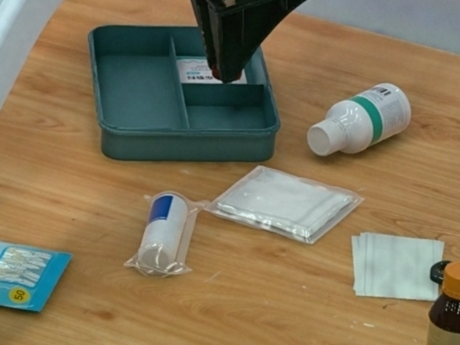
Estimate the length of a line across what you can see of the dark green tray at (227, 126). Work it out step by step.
Real span: about 16.3 cm
Edges: (94, 92), (273, 94)
Span in the image = sqrt((273 - 94)^2 + (94 - 92)^2) = 179 px
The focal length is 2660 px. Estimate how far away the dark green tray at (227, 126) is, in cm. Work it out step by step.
Depth = focal length * real span / span in the image = 2660 * 16.3 / 179 = 242.2 cm
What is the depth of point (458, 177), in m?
2.247
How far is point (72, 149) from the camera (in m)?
2.253
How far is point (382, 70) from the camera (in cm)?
243.2
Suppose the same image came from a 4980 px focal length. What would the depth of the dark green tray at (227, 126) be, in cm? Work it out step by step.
Depth = focal length * real span / span in the image = 4980 * 16.3 / 179 = 453.5 cm
